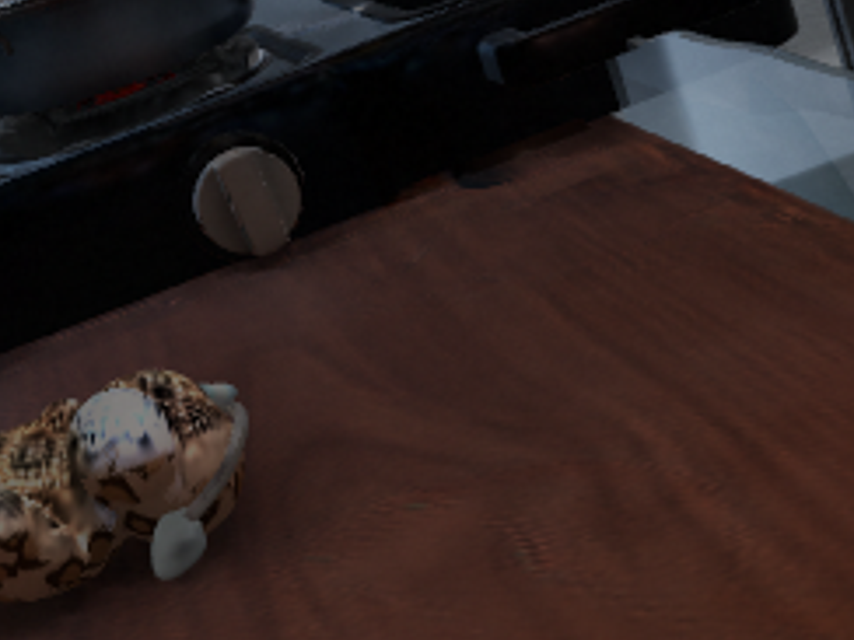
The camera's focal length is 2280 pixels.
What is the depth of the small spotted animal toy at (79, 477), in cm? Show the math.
Real size: about 3.4 cm
Edges: (67, 398), (94, 575)
Size in pixels = sqrt((94 - 67)^2 + (575 - 398)^2) = 179 px
Distance from the camera = focal length * real size / size in pixels = 2280 * 3.4 / 179 = 43.3 cm
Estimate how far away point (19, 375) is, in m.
0.59
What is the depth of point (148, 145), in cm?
61.8
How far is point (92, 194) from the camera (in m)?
0.62
